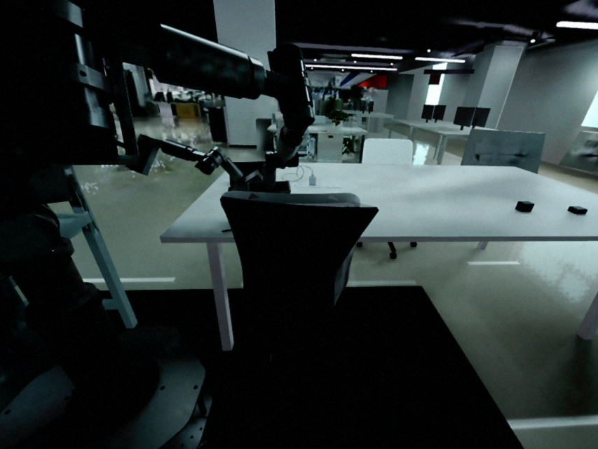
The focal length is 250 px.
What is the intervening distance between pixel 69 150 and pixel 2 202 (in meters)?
0.351

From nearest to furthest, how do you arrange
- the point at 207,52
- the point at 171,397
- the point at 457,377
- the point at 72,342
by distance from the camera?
the point at 207,52
the point at 72,342
the point at 171,397
the point at 457,377

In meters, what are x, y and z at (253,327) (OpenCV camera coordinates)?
(-0.253, 0.603, 1.491)

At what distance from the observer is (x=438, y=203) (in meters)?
1.232

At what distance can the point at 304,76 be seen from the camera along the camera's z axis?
1.498 feet

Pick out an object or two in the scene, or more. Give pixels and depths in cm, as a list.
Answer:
- chair [278,263]: 88.4 cm

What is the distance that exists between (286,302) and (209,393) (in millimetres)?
488

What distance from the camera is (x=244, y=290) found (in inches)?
38.79

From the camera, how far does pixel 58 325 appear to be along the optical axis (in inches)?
25.65

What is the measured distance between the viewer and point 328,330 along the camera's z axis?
1457 millimetres

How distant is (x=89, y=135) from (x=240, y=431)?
120.3 cm

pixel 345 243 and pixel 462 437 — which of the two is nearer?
pixel 345 243

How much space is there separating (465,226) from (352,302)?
0.889 meters

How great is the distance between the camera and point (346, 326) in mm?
1474

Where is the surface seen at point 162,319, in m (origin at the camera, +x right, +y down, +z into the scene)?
(-0.798, 0.566, 1.570)

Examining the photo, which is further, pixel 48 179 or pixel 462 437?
pixel 462 437

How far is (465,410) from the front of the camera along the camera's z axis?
1.050m

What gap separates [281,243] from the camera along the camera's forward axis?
2.595 feet
